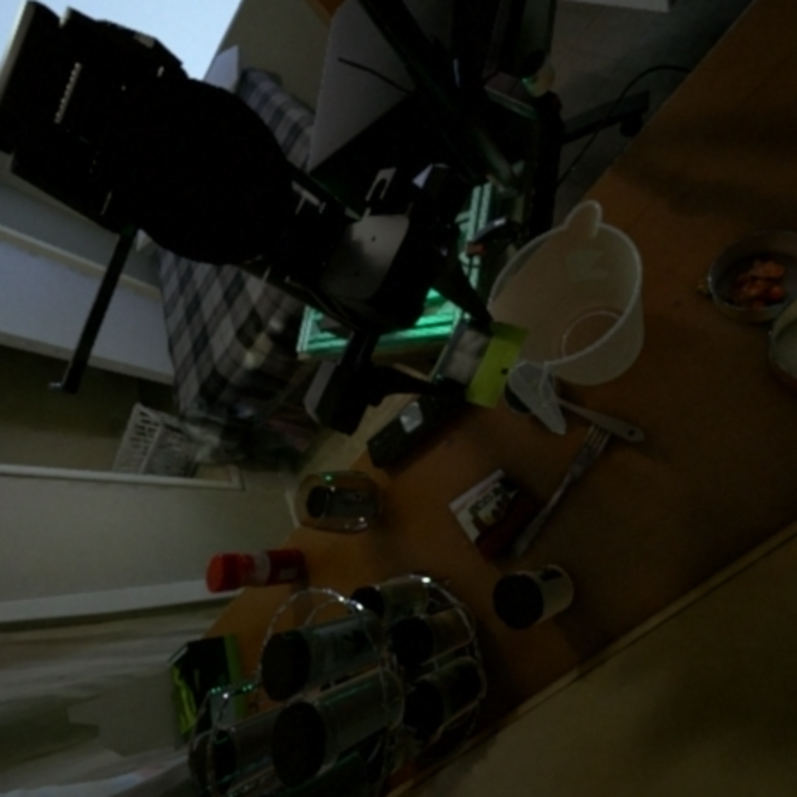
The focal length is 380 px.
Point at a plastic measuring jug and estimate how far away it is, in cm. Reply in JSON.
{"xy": [573, 332], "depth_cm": 44.2}
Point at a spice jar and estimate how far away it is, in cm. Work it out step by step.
Position in the image: (339, 637)
Endpoints: (319, 622), (338, 679)
Apparent size = √((338 − 319)² + (679 − 622)²) = 60 px
Actual size ≈ 4.4 cm
Distance from the camera = focal length × actual size / apparent size = 380 × 4.4 / 60 = 27.9 cm
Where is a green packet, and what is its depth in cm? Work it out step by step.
Position in the image: (478, 339)
Endpoints: (460, 397), (494, 321)
Apparent size = √((494 − 460)² + (397 − 321)²) = 83 px
Actual size ≈ 6.3 cm
Distance from the camera = focal length × actual size / apparent size = 380 × 6.3 / 83 = 28.8 cm
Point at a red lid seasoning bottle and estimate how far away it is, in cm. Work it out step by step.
Position in the image: (274, 562)
Endpoints: (244, 570), (305, 565)
Apparent size = √((305 − 244)² + (570 − 565)²) = 61 px
Actual size ≈ 9.6 cm
Distance from the camera = focal length × actual size / apparent size = 380 × 9.6 / 61 = 59.8 cm
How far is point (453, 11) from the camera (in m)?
0.58
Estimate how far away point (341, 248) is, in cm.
21.4
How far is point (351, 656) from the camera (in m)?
0.30
